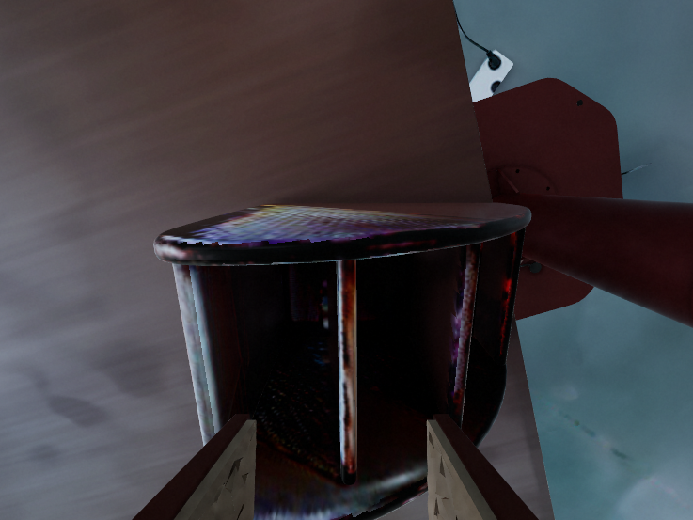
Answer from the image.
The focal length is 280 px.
Query: I want to know how far pixel column 377, row 261 is from pixel column 454, row 279. In centimeters, please. Number only.
Result: 8.0
Query: Measure pixel column 237, row 480 to pixel column 616, row 160, straight line. In centimeters, please. Number only.
Result: 92.7
Query: How far does pixel column 377, row 261 lie from the point of view of this shot, in centimeters? Number only.
Result: 19.1
Query: camera to pixel column 616, row 160 distance pls
In centimeters, please. Number only.
Result: 65.2
Query: How far from the camera would you say pixel column 269, row 260 is, in centimeters? Number only.
Result: 6.8
Query: camera-to-pixel column 325, row 370 minus camera-to-pixel column 454, row 279, in centimeters? Number only.
Result: 5.5
Query: Checking: how far is pixel column 237, row 480 from my camera right now, in centimeters? Number only.
Result: 5.6
Query: quick q: pixel column 241, row 289 under 6.2 cm from the cam?
Result: No.
